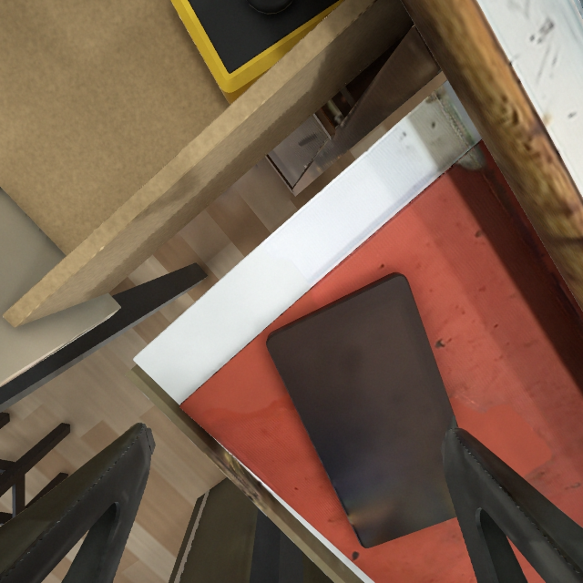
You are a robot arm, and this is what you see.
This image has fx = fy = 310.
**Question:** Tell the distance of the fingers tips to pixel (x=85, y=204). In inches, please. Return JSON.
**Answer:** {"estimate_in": 9.0}

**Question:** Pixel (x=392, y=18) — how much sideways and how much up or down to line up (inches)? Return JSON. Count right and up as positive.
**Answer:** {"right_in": 1.8, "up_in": 5.4}

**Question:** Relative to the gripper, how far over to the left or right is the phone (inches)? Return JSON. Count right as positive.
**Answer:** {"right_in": 1.2}

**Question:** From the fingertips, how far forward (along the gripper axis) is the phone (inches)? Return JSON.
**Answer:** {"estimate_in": 2.1}

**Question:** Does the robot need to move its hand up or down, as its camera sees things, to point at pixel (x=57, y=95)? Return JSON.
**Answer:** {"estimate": "up"}

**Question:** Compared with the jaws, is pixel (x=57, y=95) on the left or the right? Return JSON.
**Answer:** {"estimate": "left"}

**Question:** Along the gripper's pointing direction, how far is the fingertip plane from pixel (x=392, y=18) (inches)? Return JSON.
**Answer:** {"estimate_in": 6.0}

